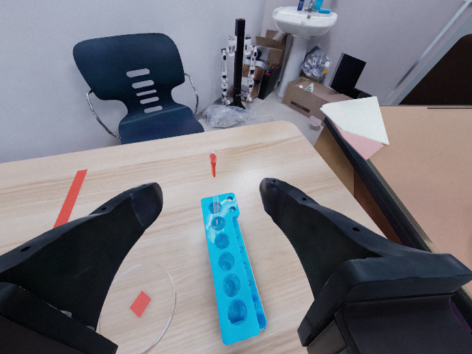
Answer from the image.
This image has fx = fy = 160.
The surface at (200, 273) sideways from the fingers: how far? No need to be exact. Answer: left by 3cm
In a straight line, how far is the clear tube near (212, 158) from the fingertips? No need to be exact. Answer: approximately 4cm
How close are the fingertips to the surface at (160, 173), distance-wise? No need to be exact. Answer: approximately 26cm
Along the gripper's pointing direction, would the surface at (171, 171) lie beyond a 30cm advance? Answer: no
